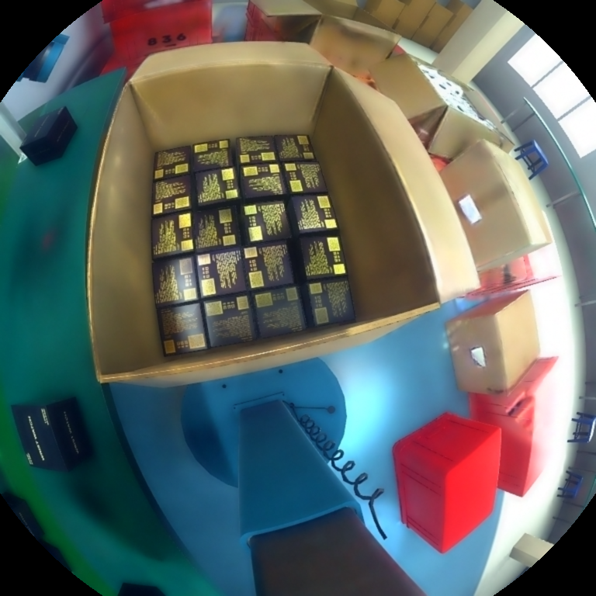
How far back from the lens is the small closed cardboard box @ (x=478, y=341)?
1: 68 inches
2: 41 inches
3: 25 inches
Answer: 2
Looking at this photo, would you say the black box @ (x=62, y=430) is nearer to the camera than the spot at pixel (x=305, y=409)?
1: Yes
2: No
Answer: 1
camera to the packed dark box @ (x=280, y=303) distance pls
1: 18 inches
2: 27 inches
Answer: 1
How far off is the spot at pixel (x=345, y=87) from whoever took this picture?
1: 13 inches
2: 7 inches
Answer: 1
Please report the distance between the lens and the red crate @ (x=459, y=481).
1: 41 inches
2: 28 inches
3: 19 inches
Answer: 2
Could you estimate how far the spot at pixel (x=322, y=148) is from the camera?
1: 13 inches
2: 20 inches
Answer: 2
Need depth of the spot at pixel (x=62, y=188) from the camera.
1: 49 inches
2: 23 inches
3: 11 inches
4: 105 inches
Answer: 3
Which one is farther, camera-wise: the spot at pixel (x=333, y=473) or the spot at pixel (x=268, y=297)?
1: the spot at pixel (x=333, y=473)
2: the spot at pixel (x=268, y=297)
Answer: 2
